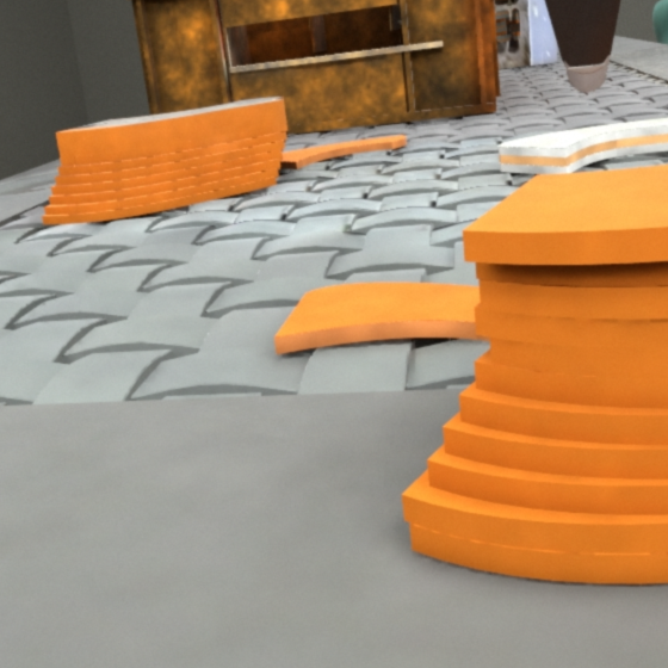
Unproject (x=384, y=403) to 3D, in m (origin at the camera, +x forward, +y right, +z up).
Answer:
(0.193, 0.010, -0.014)

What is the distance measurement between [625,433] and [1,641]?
0.092 meters

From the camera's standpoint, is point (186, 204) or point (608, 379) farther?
point (186, 204)

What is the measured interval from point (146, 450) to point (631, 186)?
0.105 m

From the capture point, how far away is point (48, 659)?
12.4 centimetres

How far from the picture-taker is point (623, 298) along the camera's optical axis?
12.2 cm

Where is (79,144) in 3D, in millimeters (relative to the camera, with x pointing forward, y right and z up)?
(455, -132, 98)

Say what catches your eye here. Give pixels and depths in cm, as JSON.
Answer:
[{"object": "yellow brown divided crate", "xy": [422, 67], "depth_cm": 68.6}, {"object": "stacked scale", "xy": [251, 107], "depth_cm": 47.9}]

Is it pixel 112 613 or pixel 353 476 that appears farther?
pixel 353 476

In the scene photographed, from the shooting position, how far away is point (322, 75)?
69.3 cm

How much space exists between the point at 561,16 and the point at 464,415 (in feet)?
0.222

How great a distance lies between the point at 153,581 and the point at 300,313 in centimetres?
11.6

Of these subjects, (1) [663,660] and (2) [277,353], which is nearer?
(1) [663,660]

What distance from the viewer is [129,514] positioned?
15.9cm

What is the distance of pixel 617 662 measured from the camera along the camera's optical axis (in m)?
0.114

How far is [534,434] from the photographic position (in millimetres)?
132

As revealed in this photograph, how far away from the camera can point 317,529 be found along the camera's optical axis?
149 millimetres

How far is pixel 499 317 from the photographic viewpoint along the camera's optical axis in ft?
0.433
